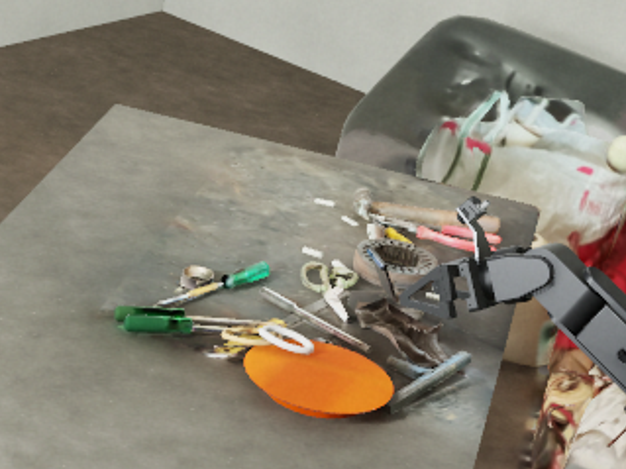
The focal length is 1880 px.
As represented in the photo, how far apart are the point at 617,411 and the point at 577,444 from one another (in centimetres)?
10.6

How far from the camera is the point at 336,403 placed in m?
2.462

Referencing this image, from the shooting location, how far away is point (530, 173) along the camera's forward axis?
4.247 meters

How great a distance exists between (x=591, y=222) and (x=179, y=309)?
1.805 metres

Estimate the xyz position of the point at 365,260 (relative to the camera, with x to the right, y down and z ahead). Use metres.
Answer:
(0.081, 0.039, 2.897)

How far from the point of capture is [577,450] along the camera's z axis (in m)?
3.694

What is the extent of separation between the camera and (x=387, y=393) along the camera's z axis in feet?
8.251

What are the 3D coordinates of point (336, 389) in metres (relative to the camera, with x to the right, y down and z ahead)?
(0.031, 0.206, 2.494)

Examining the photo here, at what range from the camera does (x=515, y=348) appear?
4.355m

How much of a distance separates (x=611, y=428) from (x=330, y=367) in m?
1.289

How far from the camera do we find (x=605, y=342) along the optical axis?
7.491 feet

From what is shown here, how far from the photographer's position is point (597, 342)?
2.288 metres

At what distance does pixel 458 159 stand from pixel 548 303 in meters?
1.942

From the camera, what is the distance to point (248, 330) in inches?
102.77
